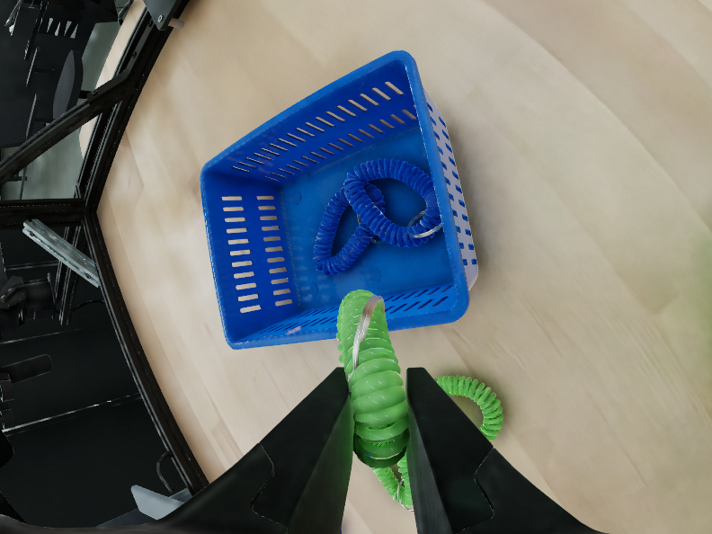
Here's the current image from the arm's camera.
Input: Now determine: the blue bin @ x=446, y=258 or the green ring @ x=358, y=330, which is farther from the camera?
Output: blue bin
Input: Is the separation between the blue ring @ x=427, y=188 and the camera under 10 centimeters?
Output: nope
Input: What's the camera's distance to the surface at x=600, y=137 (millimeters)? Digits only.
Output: 163
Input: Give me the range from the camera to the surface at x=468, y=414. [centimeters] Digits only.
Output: 21.1
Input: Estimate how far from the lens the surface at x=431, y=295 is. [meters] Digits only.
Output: 0.194
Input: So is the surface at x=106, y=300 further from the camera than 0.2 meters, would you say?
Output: yep
